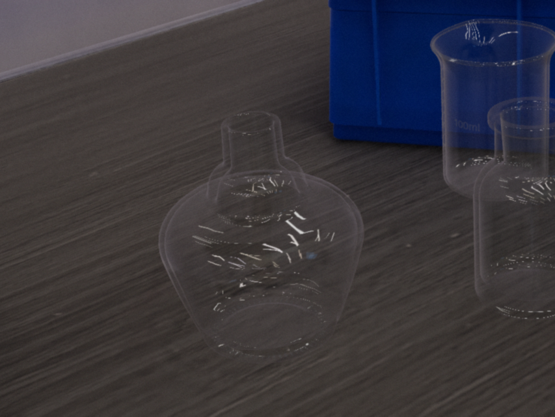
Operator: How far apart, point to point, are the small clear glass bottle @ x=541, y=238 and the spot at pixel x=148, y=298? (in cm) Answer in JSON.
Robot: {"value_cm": 16.6}
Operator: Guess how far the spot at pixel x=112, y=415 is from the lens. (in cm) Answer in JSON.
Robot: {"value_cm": 50.8}
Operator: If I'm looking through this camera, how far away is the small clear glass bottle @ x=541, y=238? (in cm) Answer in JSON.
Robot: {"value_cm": 52.6}
